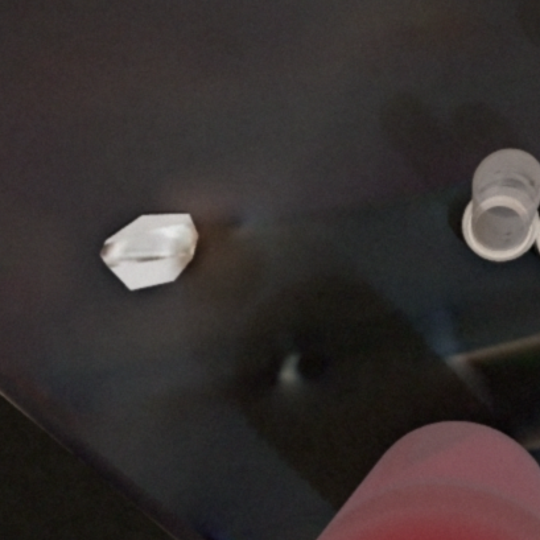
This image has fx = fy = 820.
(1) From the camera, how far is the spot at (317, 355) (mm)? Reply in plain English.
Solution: It's roughly 381 mm from the lens.
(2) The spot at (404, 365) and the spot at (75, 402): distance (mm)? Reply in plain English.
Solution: Estimated: 166 mm.
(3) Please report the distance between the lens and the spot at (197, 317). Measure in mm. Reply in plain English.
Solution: That's 397 mm.
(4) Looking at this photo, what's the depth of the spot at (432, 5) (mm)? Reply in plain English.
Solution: I'd estimate 380 mm.
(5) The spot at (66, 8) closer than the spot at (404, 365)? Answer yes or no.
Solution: no
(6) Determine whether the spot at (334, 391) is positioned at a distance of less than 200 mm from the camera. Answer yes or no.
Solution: no
